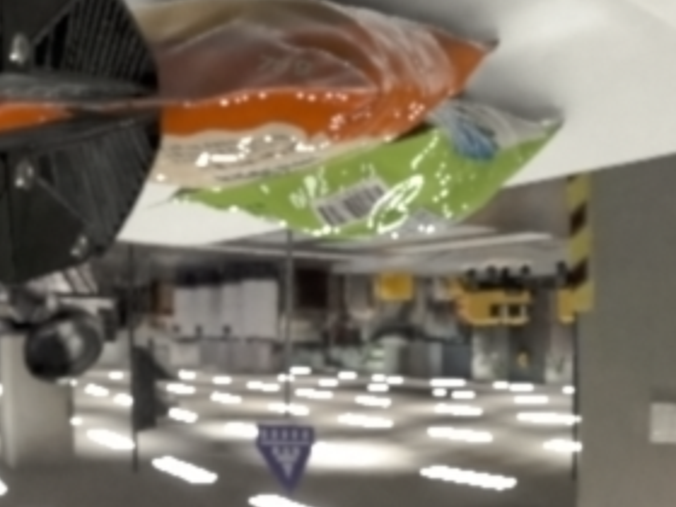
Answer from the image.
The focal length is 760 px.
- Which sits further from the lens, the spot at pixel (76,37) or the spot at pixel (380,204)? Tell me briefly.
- The spot at pixel (380,204) is deeper.
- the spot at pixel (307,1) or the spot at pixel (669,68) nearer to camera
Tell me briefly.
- That's the spot at pixel (307,1).
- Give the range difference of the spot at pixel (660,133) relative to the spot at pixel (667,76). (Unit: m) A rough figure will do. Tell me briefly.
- I'd say 0.13 metres.
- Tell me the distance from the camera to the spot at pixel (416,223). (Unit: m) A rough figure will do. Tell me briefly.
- It's roughly 0.38 metres from the lens.
